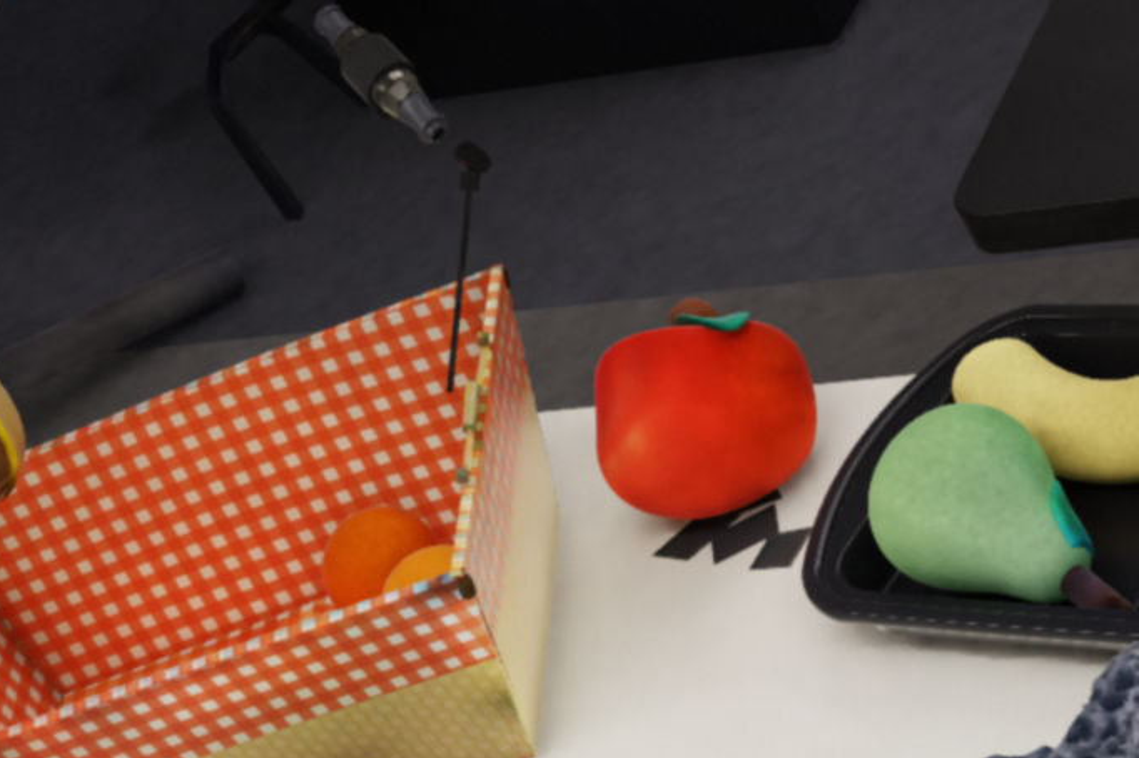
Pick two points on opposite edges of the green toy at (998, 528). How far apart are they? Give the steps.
True span ≈ 5.9 cm
Opposite edges: (912, 579), (1063, 491)
Span in the image = sqrt((1063 - 912)^2 + (579 - 491)^2) = 175 px
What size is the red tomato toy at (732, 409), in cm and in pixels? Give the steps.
True span ≈ 8.0 cm
Opposite edges: (594, 409), (816, 409)
Span in the image = 816 - 594 = 222 px
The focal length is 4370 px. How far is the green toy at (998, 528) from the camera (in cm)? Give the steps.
Distance from the camera = focal length * true span / span in the image = 4370 * 5.9 / 175 = 147.3 cm
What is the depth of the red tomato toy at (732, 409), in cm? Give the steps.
Distance from the camera = focal length * true span / span in the image = 4370 * 8.0 / 222 = 157.5 cm
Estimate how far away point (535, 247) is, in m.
3.392
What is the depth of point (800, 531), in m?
1.559
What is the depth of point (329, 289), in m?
3.497
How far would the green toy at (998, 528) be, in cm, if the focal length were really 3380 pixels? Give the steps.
Distance from the camera = focal length * true span / span in the image = 3380 * 5.9 / 175 = 114.0 cm
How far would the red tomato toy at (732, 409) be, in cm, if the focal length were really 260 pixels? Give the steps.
Distance from the camera = focal length * true span / span in the image = 260 * 8.0 / 222 = 9.4 cm
